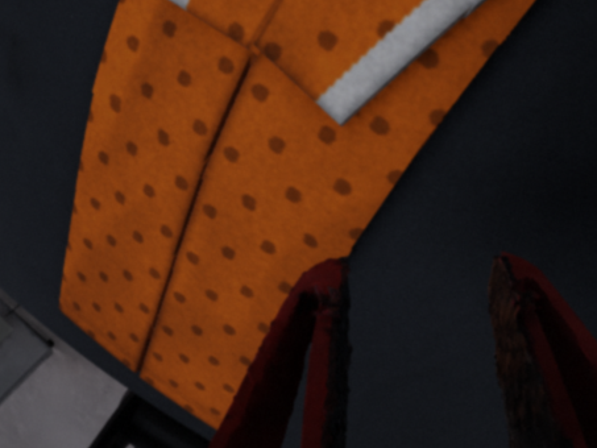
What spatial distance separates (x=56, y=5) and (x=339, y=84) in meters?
0.187

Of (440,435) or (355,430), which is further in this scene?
(355,430)

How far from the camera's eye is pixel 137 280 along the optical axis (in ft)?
1.050

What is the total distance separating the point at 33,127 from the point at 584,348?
34.4 centimetres

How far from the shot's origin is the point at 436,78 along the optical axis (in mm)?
192

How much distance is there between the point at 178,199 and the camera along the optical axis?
274mm

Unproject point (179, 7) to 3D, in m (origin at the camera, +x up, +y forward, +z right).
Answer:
(0.100, 0.222, -0.058)

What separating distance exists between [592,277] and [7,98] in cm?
37.6

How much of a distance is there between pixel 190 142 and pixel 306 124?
6.6 centimetres

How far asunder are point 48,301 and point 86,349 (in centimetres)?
5.2

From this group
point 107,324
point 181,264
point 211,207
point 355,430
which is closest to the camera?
point 211,207

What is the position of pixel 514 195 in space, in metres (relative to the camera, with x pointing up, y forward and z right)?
(0.011, 0.210, 0.094)

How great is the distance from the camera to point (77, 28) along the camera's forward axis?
263 mm

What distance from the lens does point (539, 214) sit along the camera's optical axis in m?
0.209

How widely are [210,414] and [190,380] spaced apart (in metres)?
0.035

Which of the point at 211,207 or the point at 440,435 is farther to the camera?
the point at 440,435

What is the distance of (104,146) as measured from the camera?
28.0cm

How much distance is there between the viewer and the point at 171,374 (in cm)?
35.5

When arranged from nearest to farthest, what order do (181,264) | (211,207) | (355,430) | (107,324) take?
(211,207), (181,264), (355,430), (107,324)

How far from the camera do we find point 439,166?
0.715ft

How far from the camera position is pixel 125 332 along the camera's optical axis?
35.4 cm

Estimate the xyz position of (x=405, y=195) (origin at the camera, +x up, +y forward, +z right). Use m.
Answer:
(0.013, 0.231, 0.049)

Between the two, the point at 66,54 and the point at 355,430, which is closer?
the point at 66,54
